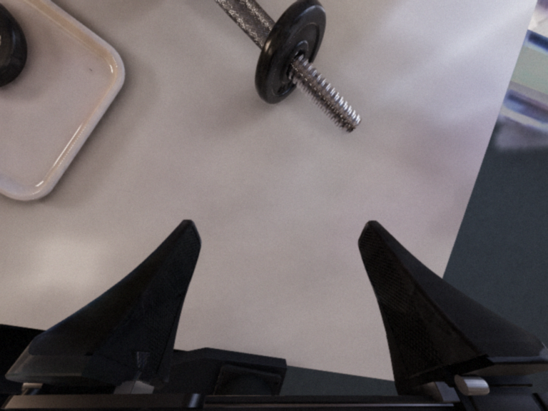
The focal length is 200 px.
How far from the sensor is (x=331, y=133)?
26.1 centimetres

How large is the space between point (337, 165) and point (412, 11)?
22.0 centimetres

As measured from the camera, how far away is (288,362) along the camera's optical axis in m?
0.287

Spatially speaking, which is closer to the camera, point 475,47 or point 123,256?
point 123,256

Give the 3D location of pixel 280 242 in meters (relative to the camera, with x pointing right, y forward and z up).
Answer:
(0.008, 0.267, -0.050)

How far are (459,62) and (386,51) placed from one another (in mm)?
110

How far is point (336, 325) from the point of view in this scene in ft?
0.953

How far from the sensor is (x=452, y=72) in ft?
0.893

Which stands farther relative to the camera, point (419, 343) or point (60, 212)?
point (60, 212)

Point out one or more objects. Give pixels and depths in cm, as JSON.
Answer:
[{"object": "silver dumbbell bar", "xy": [311, 77], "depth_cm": 19.4}, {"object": "black plate", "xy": [279, 51], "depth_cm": 16.4}]

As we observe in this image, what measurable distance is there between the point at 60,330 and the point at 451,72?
17.14 inches

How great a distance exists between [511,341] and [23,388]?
0.140m

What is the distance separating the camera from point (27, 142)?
0.217 meters

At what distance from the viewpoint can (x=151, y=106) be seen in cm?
23.2

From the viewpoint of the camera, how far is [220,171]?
0.815 feet

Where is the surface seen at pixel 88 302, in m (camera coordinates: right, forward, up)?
(-0.231, 0.245, -0.120)

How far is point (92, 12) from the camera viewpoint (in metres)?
0.215
